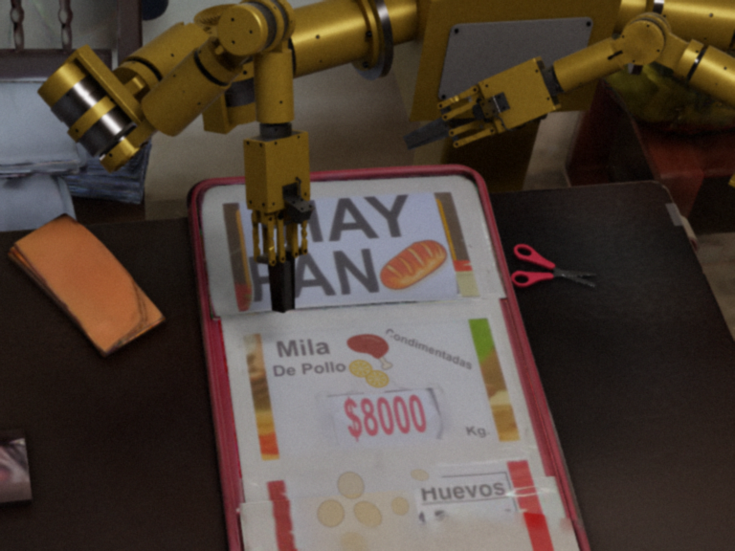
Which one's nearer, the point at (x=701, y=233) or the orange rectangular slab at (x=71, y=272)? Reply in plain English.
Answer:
The orange rectangular slab at (x=71, y=272), I think.
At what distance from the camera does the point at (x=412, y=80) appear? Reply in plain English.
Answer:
I'd say 2.48 metres.
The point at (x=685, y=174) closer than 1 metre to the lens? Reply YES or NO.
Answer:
NO.
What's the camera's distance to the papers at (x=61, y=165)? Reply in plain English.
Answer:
About 2.68 metres.
